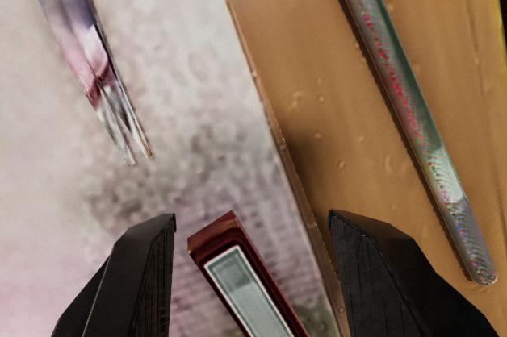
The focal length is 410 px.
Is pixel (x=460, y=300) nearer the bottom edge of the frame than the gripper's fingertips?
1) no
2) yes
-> 2)
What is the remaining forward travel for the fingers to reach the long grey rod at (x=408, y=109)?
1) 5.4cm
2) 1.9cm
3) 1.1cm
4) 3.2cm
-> 4)
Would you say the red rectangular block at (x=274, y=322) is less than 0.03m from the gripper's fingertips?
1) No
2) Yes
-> 1)
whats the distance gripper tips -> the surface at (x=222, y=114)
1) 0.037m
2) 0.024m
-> 1)
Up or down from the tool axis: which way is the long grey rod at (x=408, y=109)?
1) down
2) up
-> 2)
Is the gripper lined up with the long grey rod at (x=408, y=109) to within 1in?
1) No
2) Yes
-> 1)
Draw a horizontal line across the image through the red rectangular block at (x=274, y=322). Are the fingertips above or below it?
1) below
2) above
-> 2)
